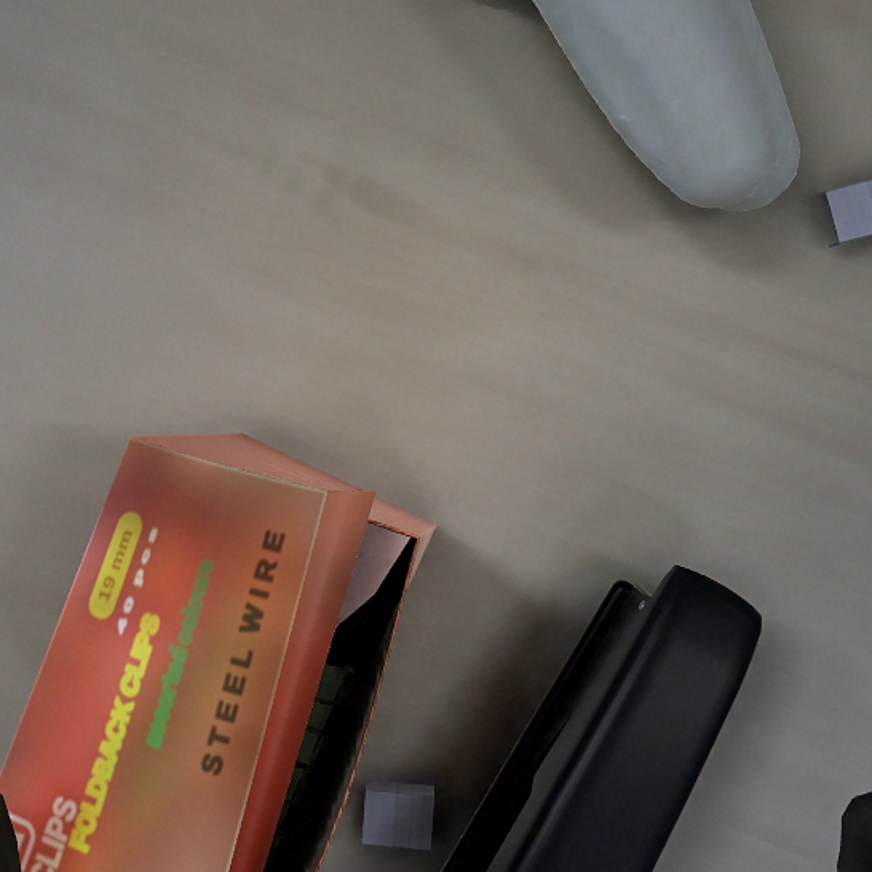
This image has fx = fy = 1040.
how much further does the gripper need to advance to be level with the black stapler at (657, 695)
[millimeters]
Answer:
86 mm.
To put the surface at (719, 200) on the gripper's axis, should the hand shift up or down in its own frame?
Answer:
Up.
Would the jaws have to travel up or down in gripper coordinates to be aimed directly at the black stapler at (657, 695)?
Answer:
Down.
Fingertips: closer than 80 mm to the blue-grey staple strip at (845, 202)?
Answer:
No.
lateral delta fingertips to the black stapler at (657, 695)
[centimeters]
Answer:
Right by 4.9 cm.
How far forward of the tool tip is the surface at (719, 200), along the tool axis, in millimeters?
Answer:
142 mm.
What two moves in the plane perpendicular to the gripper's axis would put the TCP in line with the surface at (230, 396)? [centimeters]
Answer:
Left by 4.4 cm, down by 4.0 cm.
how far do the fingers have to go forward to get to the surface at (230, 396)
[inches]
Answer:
5.9 in.
